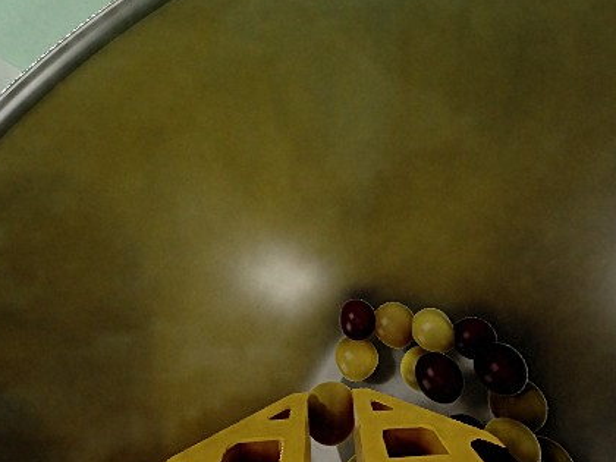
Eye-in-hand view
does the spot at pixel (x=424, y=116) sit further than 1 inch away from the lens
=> Yes.
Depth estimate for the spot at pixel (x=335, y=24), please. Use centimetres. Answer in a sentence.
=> From the lens, the spot at pixel (x=335, y=24) is about 7.3 centimetres away.
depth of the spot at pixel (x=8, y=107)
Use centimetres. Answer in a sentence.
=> In this image, the depth of the spot at pixel (x=8, y=107) is roughly 6.9 centimetres.
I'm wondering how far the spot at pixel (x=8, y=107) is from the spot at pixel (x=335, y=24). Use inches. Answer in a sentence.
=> The spot at pixel (x=335, y=24) and the spot at pixel (x=8, y=107) are 2.8 inches apart.
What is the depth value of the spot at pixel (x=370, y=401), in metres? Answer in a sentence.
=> Seen from the camera, the spot at pixel (x=370, y=401) lies at a depth of 0.073 metres.
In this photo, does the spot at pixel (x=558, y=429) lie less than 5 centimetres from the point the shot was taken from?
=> No.
